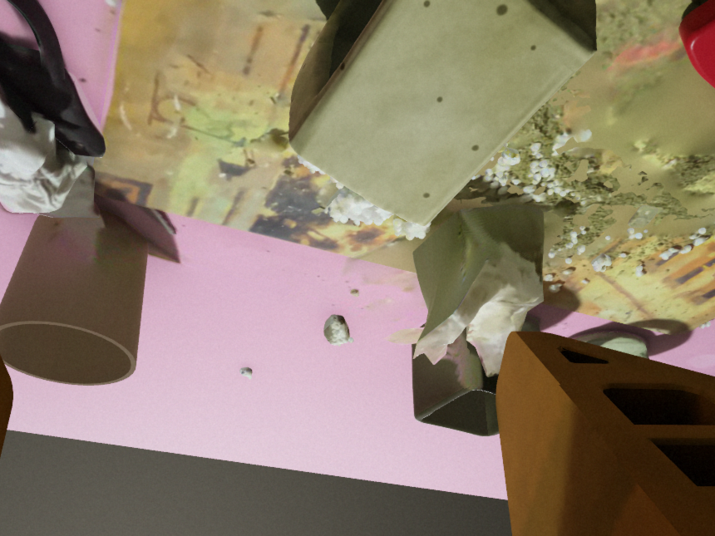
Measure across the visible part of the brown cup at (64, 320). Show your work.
True span ≈ 10.8 cm
Opposite edges: (58, 382), (76, 216)
Apparent span = √((76 - 58)² + (382 - 216)²) = 167 px
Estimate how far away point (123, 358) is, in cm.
41.2
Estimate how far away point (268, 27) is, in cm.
28.3
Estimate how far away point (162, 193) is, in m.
0.379
